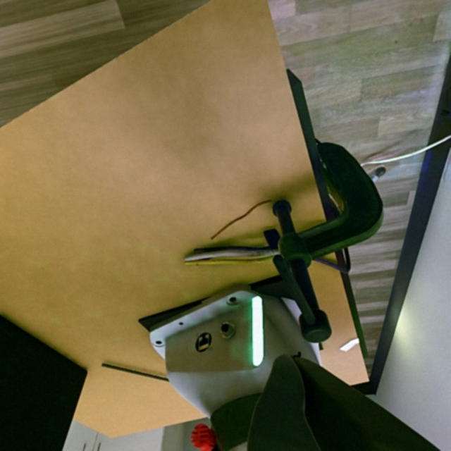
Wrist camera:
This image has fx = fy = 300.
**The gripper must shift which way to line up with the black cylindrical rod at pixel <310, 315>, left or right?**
To grasp the black cylindrical rod at pixel <310, 315>, the jaws have to slide right.

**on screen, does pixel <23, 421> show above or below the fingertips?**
Pixel <23, 421> appears below the fingertips in the picture.

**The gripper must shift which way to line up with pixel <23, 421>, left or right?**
To grasp pixel <23, 421>, the jaws have to slide left.

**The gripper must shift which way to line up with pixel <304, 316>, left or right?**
To grasp pixel <304, 316>, the jaws have to slide right.

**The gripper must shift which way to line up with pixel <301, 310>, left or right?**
To grasp pixel <301, 310>, the jaws have to slide right.

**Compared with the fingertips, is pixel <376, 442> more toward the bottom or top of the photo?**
Pixel <376, 442> is nearer the bottom of the photo than the fingertips.

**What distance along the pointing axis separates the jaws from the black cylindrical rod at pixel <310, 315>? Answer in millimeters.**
Along where the gripper points, the separation between its tips and the black cylindrical rod at pixel <310, 315> is 26 mm.

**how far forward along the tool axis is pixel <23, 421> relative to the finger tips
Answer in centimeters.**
Counting only the direction the gripper points, pixel <23, 421> is ahead of the jaw tips by 21.6 cm.

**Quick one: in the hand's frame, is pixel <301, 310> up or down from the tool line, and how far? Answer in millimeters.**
For the arm to point straight at pixel <301, 310>, its up/down shift in the gripper's own frame is 25 mm up.

